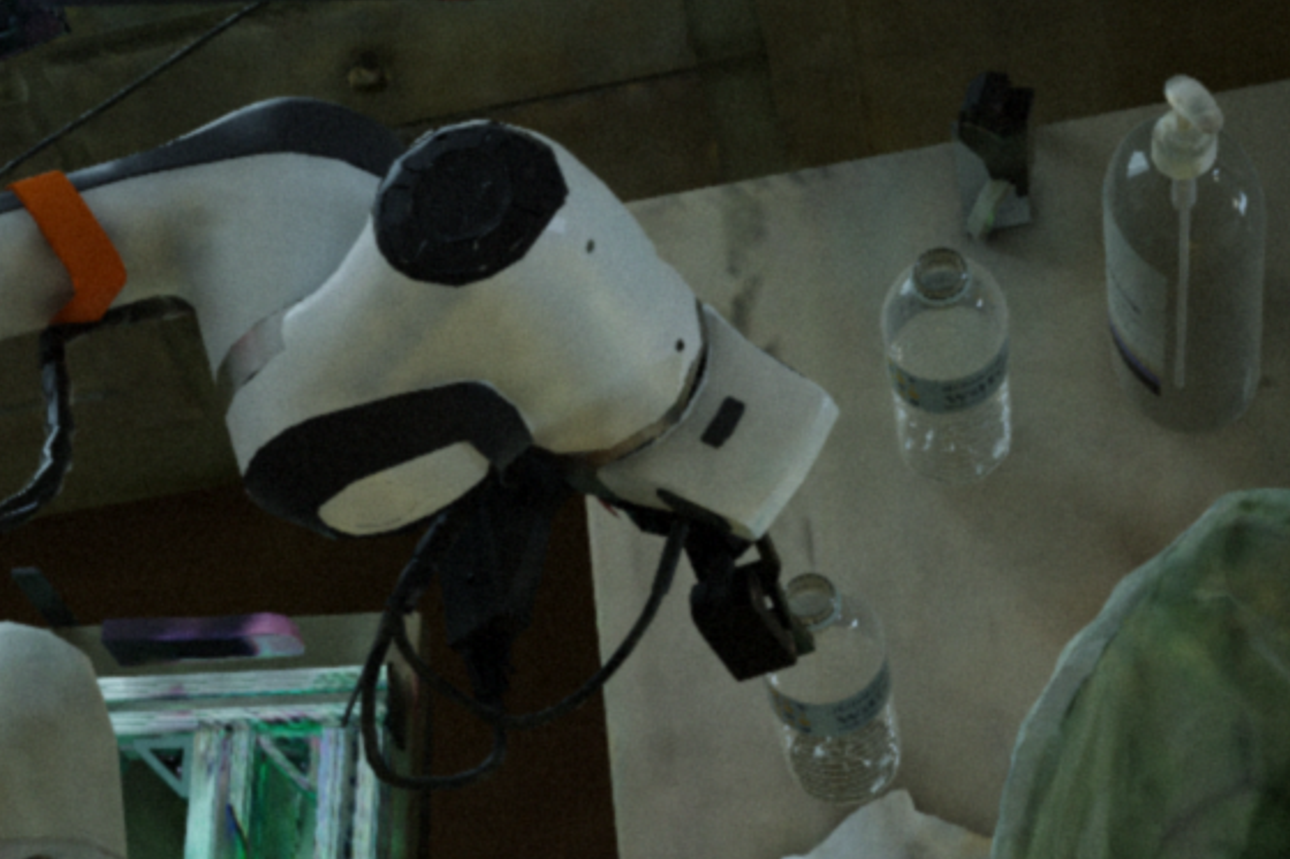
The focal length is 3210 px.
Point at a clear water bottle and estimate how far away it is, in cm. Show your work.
Pixel: (832, 689)
Opposite edges: (767, 697), (891, 680)
Size in pixels = √((891 - 767)² + (697 - 680)²) = 125 px
Actual size ≈ 6.1 cm
Distance = focal length · actual size / size in pixels = 3210 · 6.1 / 125 = 156.6 cm
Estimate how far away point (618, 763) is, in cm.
171.1
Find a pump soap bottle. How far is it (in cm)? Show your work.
Pixel: (1203, 335)
Opposite edges: (1105, 274), (1264, 274)
Size in pixels = 1264 - 1105 = 159 px
Actual size ≈ 7.7 cm
Distance = focal length · actual size / size in pixels = 3210 · 7.7 / 159 = 155.5 cm
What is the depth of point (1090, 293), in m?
1.729
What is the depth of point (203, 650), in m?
1.889
